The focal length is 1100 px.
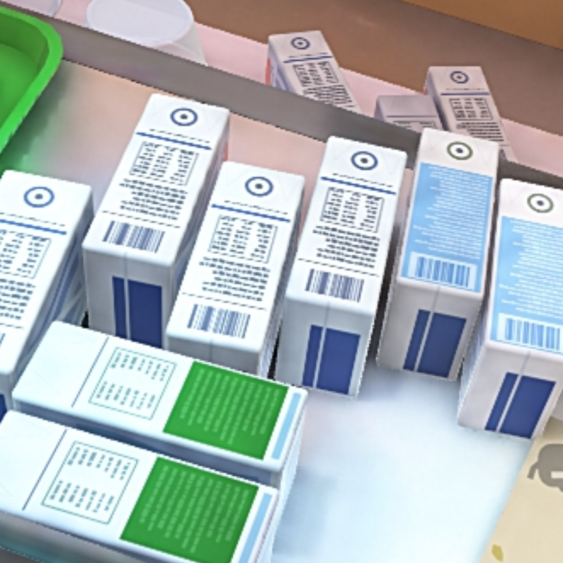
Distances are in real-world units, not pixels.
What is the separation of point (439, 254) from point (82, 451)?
177 millimetres

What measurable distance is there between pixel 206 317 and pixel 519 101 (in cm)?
176.2

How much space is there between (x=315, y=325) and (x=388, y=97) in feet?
1.020

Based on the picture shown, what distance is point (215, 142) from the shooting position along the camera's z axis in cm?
51.6

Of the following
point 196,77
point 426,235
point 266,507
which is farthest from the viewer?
point 196,77

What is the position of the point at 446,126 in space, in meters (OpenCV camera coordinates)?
(0.111, -0.104, 0.731)

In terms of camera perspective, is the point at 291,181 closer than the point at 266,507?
No

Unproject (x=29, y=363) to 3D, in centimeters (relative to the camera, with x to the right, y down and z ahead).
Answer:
(-9.5, 3.1, 42.6)

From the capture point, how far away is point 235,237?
1.564 feet

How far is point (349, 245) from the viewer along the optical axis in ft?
1.571

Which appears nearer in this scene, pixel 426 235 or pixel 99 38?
pixel 426 235

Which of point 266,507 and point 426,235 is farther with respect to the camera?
point 426,235

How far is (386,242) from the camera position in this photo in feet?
1.583

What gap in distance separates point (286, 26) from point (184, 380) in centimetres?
184.5

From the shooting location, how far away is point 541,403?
0.471m

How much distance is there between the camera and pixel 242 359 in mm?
444

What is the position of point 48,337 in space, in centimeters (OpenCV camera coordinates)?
(-8.9, 2.2, 43.4)

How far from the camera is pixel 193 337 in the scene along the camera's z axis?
1.444ft

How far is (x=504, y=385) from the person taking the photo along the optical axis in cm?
46.6

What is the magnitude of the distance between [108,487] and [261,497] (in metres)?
0.054

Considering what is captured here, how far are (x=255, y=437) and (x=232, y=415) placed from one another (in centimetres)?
1.3

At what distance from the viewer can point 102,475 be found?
0.395 meters

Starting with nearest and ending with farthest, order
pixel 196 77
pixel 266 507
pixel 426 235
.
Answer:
pixel 266 507
pixel 426 235
pixel 196 77
